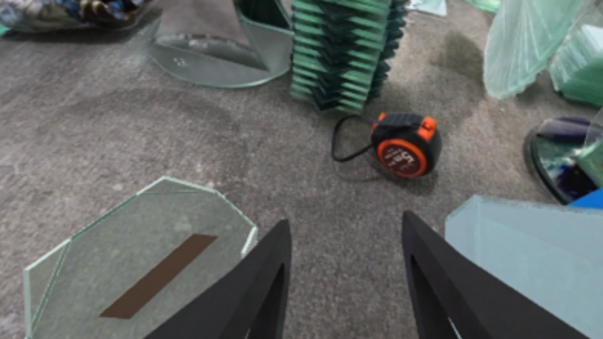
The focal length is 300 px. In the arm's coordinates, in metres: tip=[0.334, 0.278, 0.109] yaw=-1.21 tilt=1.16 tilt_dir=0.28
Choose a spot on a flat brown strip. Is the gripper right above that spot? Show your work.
Flat brown strip: pixel (138, 293)
Going straight down, the gripper lands at: (311, 306)
Gap right in the picture ~ -0.125 m
Gap up in the picture ~ 0.008 m
Picture right, in the arm's axes = (cos(yaw), sin(yaw)) = (cos(-1.21), sin(-1.21)) = (0.353, -0.936)
Picture up, in the arm's axes = (-sin(yaw), cos(yaw)) = (0.936, 0.353)
Move = gap right * picture right + gap up * picture up = -0.125 * (0.353, -0.936) + 0.008 * (0.936, 0.353) = (-0.037, 0.120) m
Target = tip + move = (0.334, 0.278) + (-0.037, 0.120) = (0.297, 0.398) m
Length of the move = sqrt((-0.037)**2 + 0.120**2) = 0.126 m
Lined up (within 0.02 m)? 0.126 >= 0.02, so no
